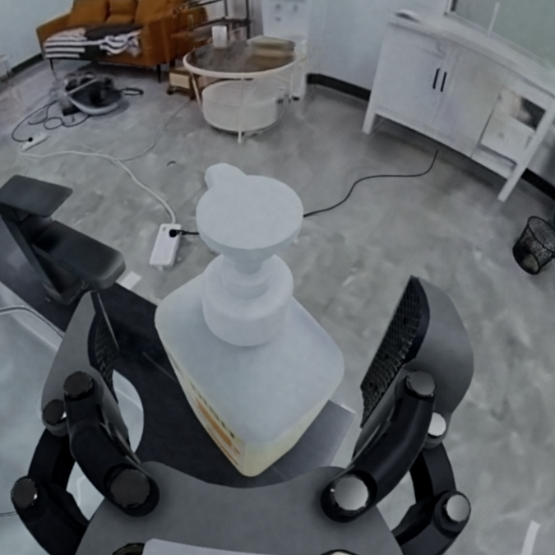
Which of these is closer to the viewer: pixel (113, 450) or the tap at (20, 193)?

pixel (113, 450)

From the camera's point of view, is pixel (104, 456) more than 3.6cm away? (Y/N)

Y

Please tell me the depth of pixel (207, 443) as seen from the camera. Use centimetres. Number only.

34.0

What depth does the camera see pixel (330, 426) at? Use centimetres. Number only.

36.2

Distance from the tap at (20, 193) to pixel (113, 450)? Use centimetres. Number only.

34.8

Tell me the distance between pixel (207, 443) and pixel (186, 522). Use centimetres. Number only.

31.4

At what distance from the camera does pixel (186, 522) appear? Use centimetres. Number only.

5.7

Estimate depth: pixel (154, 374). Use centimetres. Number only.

38.1

